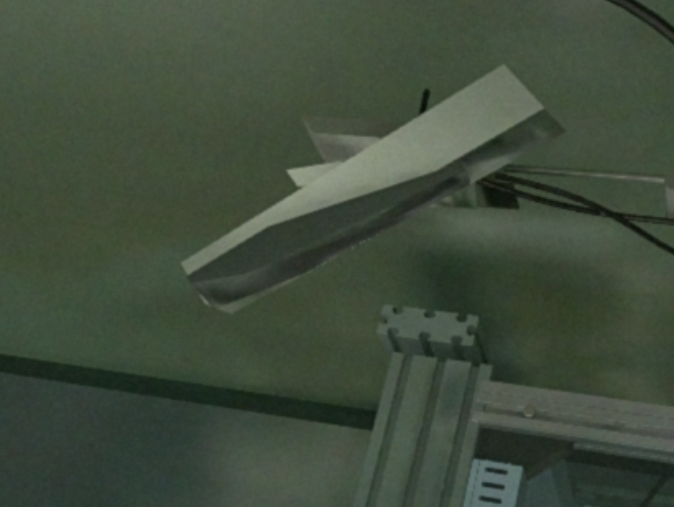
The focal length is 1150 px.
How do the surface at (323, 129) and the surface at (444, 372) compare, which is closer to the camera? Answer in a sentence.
Pretty sure it's the surface at (323, 129).
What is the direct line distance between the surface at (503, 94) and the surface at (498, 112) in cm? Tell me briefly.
0.9 cm or so.
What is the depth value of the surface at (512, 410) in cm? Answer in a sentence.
That's 95.3 cm.
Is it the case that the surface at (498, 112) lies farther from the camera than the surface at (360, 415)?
No
